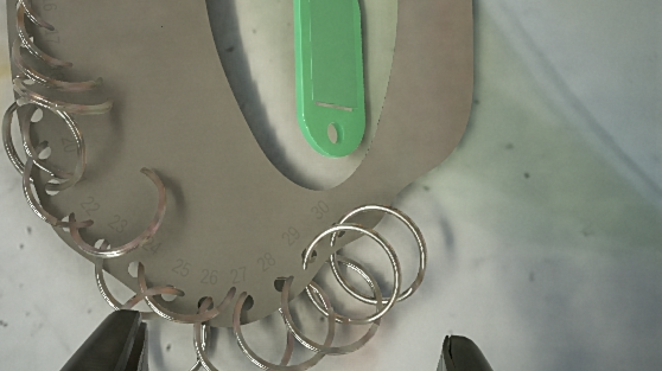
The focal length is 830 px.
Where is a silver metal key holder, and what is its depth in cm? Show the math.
Pixel: (159, 167)
Edges: (8, 42), (473, 39)
Size in the image = √((473 − 8)² + (42 − 39)²) = 465 px
Actual size ≈ 11.9 cm
Depth = focal length × actual size ÷ size in the image = 830 × 11.9 ÷ 465 = 21.2 cm
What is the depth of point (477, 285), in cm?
20.4
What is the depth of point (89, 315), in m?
0.205
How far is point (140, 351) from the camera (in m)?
0.093
